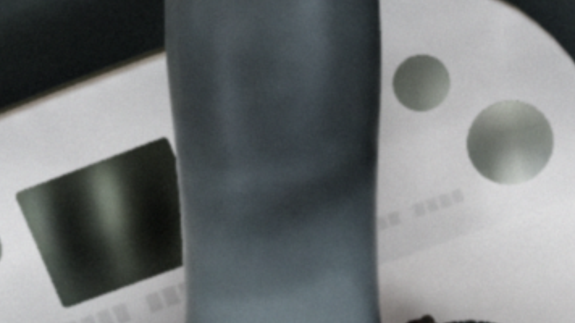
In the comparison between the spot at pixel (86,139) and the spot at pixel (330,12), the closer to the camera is the spot at pixel (330,12).
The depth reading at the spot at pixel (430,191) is 17.6 centimeters.
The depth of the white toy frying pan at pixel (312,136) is 11.2 centimeters.
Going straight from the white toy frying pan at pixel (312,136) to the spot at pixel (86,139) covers 7.3 centimeters.
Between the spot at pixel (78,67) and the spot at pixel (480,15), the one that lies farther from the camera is the spot at pixel (78,67).
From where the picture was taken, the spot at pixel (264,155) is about 11.2 centimeters away.
